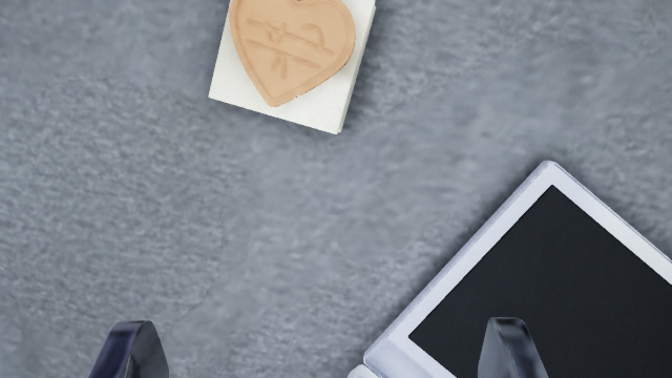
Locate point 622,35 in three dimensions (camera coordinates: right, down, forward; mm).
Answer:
(108, -58, 183)

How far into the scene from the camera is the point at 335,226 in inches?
8.17

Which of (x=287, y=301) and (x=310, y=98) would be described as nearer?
(x=310, y=98)

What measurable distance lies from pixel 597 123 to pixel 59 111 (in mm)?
223

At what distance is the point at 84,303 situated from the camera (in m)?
0.224

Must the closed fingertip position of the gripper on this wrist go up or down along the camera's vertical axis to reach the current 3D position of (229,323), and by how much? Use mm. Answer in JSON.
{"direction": "down", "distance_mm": 30}

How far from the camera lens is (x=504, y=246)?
0.193m

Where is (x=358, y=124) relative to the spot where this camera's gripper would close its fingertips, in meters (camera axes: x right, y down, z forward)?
(0.012, -0.057, 0.087)

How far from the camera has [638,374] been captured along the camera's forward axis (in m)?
0.196

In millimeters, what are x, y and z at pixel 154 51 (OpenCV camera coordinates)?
(-76, -57, 203)

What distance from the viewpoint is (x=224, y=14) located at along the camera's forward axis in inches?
7.76

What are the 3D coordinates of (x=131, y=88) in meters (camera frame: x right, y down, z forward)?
(-0.087, -0.043, 0.206)

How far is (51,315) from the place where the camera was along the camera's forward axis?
0.227 m

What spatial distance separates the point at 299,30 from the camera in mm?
173

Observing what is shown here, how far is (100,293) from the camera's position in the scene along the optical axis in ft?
0.729

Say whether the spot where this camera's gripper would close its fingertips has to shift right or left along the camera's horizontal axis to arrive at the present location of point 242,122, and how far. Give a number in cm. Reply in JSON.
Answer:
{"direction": "left", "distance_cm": 3.6}

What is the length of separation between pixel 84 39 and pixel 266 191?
3.92 inches

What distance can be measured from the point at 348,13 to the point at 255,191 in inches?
3.24

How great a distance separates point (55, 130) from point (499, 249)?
19.5 centimetres

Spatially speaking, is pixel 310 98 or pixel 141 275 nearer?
pixel 310 98

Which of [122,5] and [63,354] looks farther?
[63,354]

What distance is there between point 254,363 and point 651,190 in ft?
0.600

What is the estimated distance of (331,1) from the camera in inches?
6.69

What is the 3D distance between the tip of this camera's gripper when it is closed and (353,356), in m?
0.114

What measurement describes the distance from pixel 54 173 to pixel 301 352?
136 mm

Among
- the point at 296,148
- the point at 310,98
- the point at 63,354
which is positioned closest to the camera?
the point at 310,98

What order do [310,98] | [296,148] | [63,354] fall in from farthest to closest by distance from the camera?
[63,354] > [296,148] > [310,98]
